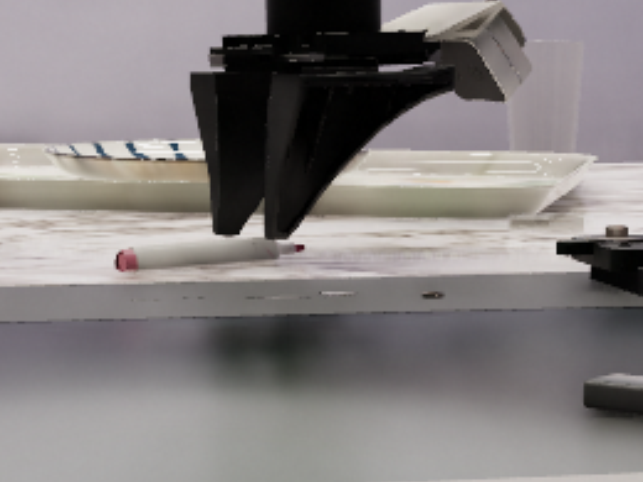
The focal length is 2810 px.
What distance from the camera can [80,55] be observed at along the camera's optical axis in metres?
2.001

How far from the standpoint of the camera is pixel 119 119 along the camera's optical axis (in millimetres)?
2012

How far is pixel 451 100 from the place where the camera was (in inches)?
81.39

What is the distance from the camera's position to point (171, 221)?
159.8cm

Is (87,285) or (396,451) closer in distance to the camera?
(396,451)

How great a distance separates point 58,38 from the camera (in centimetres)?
199.6

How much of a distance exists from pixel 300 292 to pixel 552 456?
1.358 feet

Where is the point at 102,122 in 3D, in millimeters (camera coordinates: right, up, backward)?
(-157, 85, -2009)

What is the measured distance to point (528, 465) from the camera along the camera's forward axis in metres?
0.808

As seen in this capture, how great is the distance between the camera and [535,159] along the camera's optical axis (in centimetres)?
188.5

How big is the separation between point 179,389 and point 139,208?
0.702 metres

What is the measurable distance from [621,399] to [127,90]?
1149mm

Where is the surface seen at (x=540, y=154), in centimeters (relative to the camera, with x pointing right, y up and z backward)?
(14.6, 5.8, -188.8)

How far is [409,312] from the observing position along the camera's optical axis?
1.163 meters

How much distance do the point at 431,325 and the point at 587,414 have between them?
22.6 centimetres
